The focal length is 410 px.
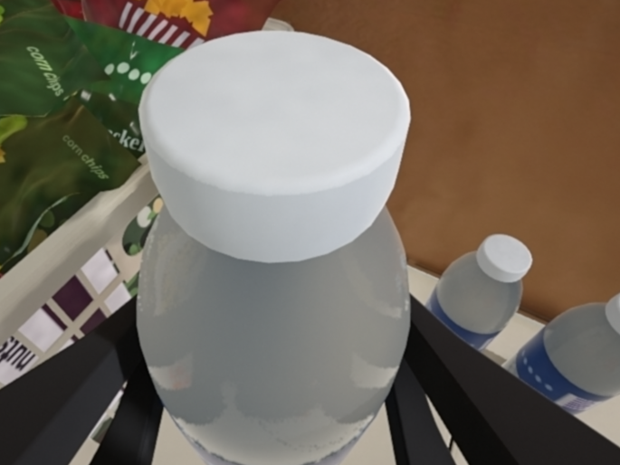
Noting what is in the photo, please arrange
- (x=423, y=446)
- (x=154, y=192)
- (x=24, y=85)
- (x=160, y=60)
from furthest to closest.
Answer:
(x=160, y=60), (x=154, y=192), (x=24, y=85), (x=423, y=446)

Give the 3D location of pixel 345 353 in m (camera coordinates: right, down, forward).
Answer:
(0.004, 0.016, 0.057)

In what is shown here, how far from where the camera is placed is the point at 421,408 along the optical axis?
0.317 ft

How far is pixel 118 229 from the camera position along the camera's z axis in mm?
193

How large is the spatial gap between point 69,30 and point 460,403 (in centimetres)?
21.0

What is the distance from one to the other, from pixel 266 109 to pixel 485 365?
0.056 meters

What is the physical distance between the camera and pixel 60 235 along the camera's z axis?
0.171 metres

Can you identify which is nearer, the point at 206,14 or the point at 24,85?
the point at 24,85

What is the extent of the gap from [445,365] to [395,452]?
1.56 inches

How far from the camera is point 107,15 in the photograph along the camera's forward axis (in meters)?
0.291

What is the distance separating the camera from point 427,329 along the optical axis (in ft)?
0.266

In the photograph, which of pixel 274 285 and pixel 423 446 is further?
pixel 423 446

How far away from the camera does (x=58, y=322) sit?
203 millimetres

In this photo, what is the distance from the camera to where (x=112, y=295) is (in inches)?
9.27

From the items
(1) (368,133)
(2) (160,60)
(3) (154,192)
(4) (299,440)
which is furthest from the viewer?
(2) (160,60)

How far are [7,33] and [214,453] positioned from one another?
0.626ft

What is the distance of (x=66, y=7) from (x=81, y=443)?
15.83 inches

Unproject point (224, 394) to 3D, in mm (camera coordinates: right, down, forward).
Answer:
(-12, 22, 58)

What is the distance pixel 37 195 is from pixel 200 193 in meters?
0.170

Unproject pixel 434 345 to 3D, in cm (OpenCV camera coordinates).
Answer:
(2.1, 1.9, 7.6)

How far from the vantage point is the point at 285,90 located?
0.043 meters

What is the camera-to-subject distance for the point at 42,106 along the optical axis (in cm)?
14.0

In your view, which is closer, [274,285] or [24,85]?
[274,285]
